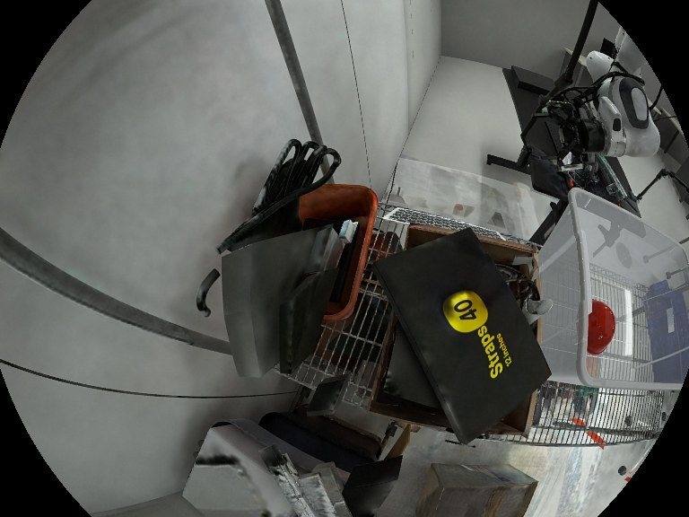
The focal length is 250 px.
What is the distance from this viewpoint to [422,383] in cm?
26.4

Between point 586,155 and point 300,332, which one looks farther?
point 586,155

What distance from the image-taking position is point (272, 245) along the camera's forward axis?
0.933 feet

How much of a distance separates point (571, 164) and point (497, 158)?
1523 millimetres

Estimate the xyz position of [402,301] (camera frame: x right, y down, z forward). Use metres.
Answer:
(0.069, 0.051, 0.290)

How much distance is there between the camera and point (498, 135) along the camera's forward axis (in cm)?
177.4

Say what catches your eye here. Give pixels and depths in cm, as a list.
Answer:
- black box [451, 333]: 27.2 cm
- grey pack [322, 254]: 37.5 cm

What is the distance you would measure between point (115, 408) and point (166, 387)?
13.5 centimetres

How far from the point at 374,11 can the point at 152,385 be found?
1437mm

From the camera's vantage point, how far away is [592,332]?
0.385 m

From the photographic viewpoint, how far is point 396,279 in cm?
30.3

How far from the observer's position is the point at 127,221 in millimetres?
266

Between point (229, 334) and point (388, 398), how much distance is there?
0.254m

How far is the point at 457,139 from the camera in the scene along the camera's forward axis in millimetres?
1802

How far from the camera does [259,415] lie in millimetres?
818

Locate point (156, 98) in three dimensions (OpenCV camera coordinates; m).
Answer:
(-0.274, -0.233, 0.236)

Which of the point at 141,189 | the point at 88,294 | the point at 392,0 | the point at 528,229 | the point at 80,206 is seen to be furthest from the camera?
the point at 528,229

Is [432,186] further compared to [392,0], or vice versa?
[432,186]
